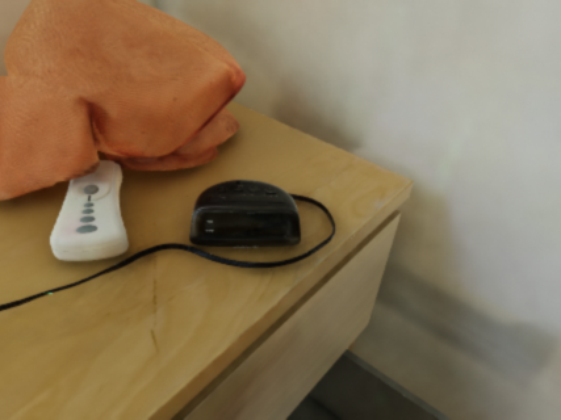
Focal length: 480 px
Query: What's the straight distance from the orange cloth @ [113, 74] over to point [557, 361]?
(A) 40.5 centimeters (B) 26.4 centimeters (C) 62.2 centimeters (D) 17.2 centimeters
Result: C
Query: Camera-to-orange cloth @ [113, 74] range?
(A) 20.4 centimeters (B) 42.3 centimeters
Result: B
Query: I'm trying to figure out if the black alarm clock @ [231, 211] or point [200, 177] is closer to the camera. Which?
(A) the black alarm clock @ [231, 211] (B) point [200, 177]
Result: A
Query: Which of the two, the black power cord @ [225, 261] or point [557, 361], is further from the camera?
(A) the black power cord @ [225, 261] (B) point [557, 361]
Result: B
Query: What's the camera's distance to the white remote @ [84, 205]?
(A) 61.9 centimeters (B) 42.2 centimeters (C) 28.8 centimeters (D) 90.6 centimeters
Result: B
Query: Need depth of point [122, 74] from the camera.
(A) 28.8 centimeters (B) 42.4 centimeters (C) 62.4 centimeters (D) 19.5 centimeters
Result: B
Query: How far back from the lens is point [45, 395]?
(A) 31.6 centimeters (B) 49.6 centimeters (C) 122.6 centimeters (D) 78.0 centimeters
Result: A
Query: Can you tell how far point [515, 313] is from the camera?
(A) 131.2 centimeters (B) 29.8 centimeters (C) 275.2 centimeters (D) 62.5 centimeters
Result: D
